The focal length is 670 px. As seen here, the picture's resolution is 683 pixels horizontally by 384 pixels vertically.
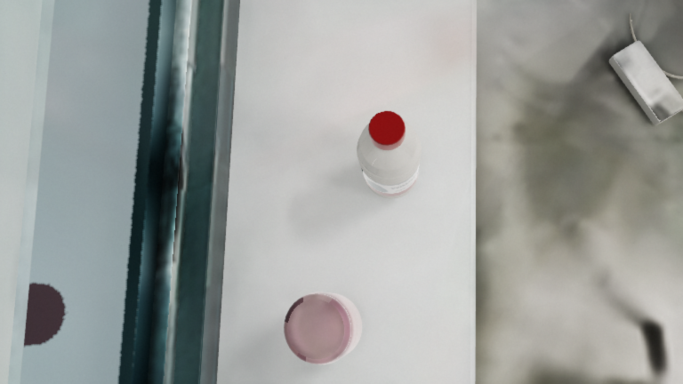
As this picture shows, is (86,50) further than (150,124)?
No

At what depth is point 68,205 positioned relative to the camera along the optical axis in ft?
1.717

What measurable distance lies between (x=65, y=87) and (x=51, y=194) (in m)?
0.084

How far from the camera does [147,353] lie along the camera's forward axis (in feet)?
2.255

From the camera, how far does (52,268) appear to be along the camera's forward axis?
501 millimetres

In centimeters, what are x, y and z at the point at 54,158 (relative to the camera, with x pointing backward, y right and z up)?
(-50.1, -21.6, 2.5)

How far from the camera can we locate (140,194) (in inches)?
26.05

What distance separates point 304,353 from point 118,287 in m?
0.186

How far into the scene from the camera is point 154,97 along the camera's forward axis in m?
0.694

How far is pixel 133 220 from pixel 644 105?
0.887m

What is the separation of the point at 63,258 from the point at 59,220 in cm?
3.1

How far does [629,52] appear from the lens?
3.746 feet

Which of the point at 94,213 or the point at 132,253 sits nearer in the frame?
the point at 94,213

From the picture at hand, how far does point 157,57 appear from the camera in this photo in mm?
702

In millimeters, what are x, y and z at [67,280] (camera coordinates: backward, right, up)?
(-523, -215, -69)

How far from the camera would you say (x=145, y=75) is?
2.198 ft

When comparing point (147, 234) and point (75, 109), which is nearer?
point (75, 109)

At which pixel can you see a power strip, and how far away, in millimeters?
[638,74], 1134 millimeters
